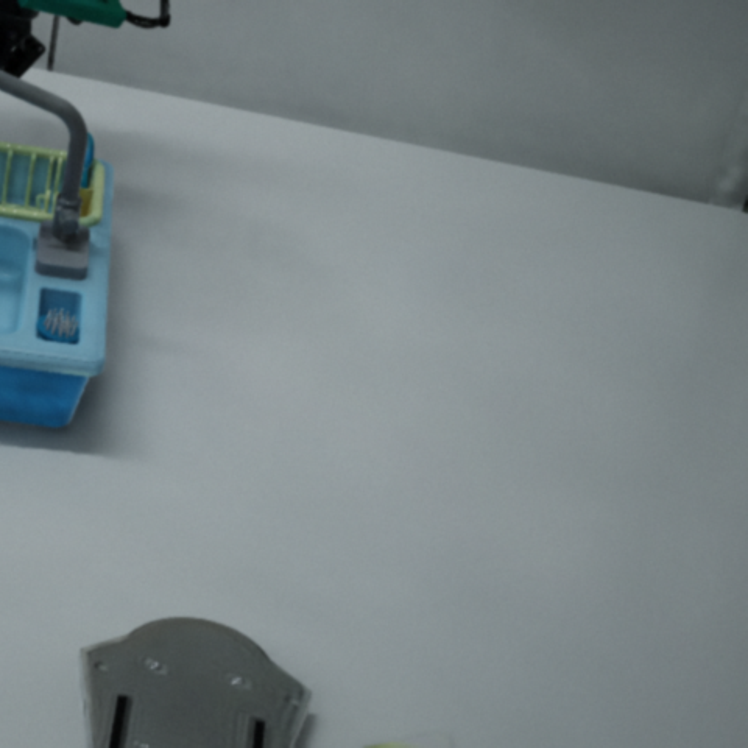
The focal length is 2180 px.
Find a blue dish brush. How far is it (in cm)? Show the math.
Location: (59, 324)
Opposite edges: (36, 326), (77, 326)
Size in pixels = 77 - 36 = 41 px
Physical size ≈ 3.9 cm
Distance = focal length * physical size / size in pixels = 2180 * 3.9 / 41 = 207.4 cm
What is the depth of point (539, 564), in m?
2.023
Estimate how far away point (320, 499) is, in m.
2.044
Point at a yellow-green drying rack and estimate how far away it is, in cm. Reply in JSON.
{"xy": [31, 212], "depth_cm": 217.0}
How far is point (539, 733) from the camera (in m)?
1.830
